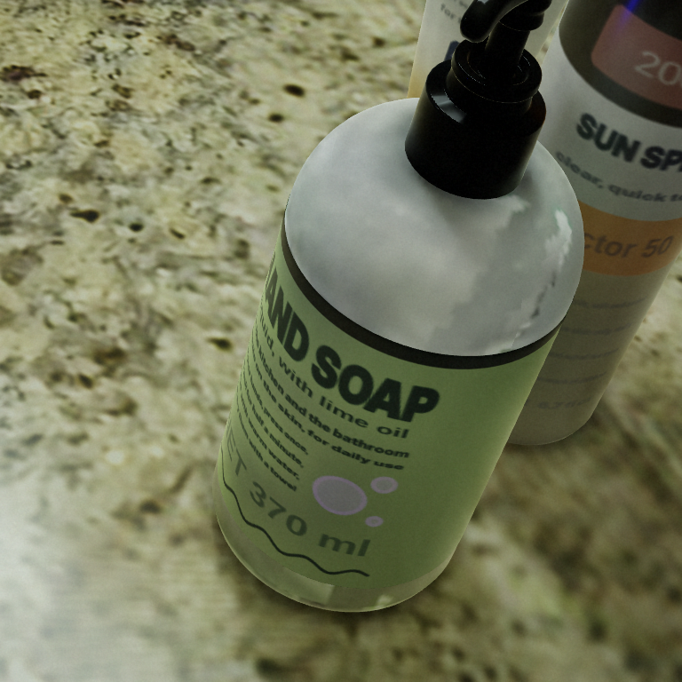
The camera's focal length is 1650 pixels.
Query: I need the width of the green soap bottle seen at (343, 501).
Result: Roughly 64 mm
